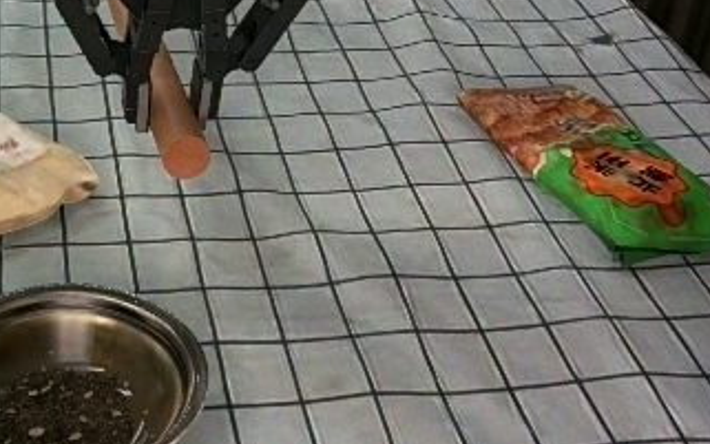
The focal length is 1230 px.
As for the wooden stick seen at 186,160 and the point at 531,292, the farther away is the point at 531,292.
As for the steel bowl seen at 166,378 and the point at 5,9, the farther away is the point at 5,9.
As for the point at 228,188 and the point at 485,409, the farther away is the point at 228,188.
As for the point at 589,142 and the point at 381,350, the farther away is the point at 589,142.
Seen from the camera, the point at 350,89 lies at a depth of 91.0 centimeters.
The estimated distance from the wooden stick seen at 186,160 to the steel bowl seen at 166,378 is 11.6 centimeters.
